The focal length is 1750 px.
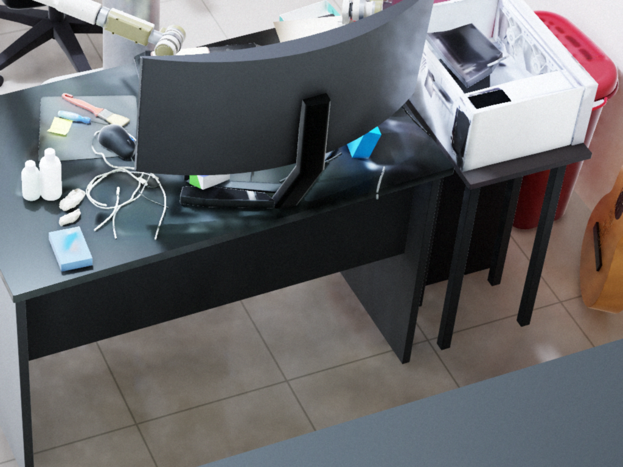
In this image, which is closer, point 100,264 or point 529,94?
point 100,264

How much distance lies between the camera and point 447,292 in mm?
4920

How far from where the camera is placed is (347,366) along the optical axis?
196.13 inches

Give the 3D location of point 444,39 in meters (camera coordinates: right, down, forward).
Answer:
(0.365, -0.533, 4.790)

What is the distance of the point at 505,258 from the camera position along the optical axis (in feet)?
17.059

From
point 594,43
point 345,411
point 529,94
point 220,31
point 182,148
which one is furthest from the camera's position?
point 220,31

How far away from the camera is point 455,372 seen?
499.6 centimetres

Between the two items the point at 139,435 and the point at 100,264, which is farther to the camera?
the point at 139,435

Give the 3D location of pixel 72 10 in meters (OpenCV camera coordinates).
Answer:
(-0.571, -0.532, 4.165)

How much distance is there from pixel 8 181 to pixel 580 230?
77.68 inches

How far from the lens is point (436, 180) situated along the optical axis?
4.527 metres

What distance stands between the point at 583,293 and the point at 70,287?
1.684 meters

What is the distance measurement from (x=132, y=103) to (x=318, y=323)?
0.937m

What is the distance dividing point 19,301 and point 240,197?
61.2 centimetres

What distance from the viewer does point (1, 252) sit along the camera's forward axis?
162.97 inches

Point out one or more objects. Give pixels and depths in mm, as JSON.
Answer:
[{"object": "short white bottle", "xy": [33, 183], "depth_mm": 4236}, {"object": "glossy black bar", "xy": [240, 200], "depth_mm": 4297}, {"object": "blue carton", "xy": [69, 255], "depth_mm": 4114}, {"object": "black mouse", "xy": [108, 138], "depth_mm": 4411}, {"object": "computer equipment", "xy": [255, 92], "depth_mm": 4030}]

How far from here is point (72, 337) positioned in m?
4.416

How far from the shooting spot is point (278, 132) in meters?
4.151
